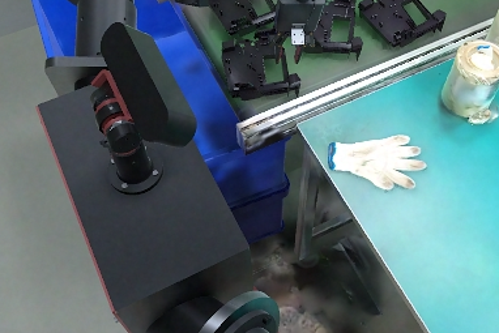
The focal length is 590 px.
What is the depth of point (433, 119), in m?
1.450
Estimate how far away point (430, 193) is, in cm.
134.2
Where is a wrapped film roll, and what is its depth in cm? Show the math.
Position in the image: (470, 94)
Opposite edges: (459, 114), (492, 41)
Size in pixels = √((492 − 459)² + (114 − 41)²) = 80 px
Physical size ≈ 18.8 cm
Distance from the camera = focal length × physical size ÷ size in pixels = 590 × 18.8 ÷ 80 = 138.7 cm
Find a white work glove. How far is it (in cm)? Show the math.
Position in the image: (380, 158)
Opposite edges: (329, 166), (423, 160)
Size in pixels = √((423 − 329)² + (166 − 160)²) = 94 px
Physical size ≈ 22.1 cm
Distance from the camera = focal length × physical size ÷ size in pixels = 590 × 22.1 ÷ 94 = 138.7 cm
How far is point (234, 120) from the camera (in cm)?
198.0
